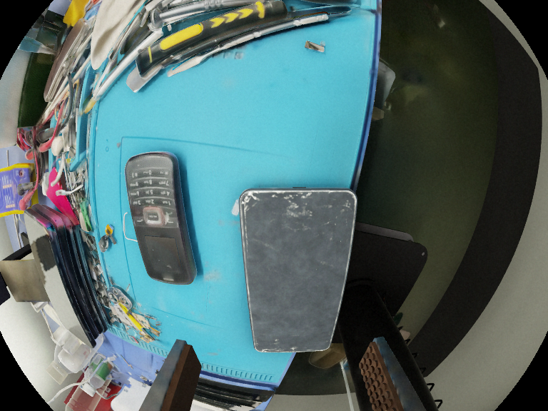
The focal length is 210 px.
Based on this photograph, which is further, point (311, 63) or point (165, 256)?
point (165, 256)

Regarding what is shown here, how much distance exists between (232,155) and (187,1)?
12.7cm

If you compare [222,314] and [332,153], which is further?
[222,314]

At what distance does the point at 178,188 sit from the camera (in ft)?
0.420

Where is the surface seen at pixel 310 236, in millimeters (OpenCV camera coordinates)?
(23, 20, 133)

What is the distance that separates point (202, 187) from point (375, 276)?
0.630m

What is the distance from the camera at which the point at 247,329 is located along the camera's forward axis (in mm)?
172

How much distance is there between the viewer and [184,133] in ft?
0.409

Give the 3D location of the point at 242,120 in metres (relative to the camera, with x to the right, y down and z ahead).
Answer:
(-0.020, -0.054, 0.122)

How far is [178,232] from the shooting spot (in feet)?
0.430

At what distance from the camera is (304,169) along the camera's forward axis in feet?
0.426

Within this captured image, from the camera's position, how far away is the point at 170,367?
5.5 centimetres

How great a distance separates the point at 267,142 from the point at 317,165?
0.115 feet

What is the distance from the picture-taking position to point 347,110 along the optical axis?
4.64 inches

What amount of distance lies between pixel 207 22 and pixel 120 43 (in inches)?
2.64

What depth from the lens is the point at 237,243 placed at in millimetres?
146
